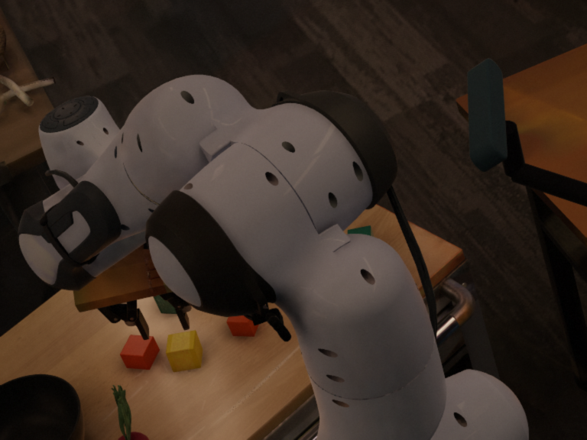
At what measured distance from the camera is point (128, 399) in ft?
5.858

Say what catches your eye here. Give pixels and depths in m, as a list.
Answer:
- yellow block (189,346): 1.779 m
- red radish (118,398): 1.644 m
- red block (134,359): 1.808 m

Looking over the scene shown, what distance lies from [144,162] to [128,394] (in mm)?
705

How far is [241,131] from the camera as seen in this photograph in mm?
1111

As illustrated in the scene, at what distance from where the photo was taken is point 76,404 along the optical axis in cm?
174.7

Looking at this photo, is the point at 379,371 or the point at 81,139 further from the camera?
the point at 81,139

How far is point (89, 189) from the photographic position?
1248 mm

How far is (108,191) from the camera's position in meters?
1.239

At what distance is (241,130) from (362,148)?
10.4 centimetres

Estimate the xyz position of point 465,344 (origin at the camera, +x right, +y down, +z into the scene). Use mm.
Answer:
(239, 172, 1900)

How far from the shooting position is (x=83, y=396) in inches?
71.39

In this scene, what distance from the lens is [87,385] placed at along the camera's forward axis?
1826 millimetres

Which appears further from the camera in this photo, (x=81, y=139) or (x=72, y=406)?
(x=72, y=406)

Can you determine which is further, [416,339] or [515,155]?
[515,155]

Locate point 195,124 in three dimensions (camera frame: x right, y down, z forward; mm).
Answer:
(-80, -78, 1112)

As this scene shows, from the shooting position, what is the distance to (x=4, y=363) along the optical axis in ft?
6.244

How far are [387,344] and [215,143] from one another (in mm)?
214

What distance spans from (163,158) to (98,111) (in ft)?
1.182
